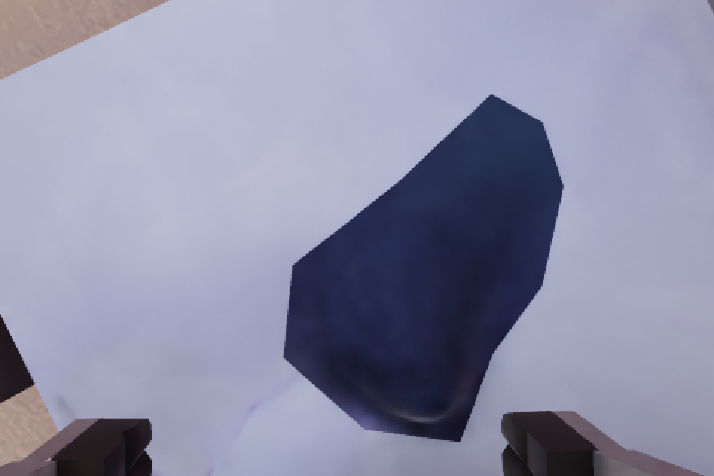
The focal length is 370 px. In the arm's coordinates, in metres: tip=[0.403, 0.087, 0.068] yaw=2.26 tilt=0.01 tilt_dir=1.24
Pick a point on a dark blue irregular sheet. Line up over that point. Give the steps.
Dark blue irregular sheet: pixel (482, 243)
Where the gripper would land: (327, 307)
Gap right in the image ≈ 0.093 m
Gap up in the image ≈ 0.037 m
Image right, in the arm's axes = (cos(yaw), sin(yaw)) = (cos(2.26), sin(2.26)) = (-0.636, 0.772)
Image up, in the arm's axes = (-sin(yaw), cos(yaw)) = (-0.772, -0.636)
Move = gap right × image right + gap up × image up = 0.093 × (-0.636, 0.772) + 0.037 × (-0.772, -0.636) = (-0.088, 0.048) m
New position = tip + move = (0.403, 0.087) + (-0.088, 0.048) = (0.315, 0.135) m
Length of the move = √((-0.088)² + 0.048²) = 0.100 m
Lined up before moving (within 0.02 m)? 0.100 ≥ 0.02, so no
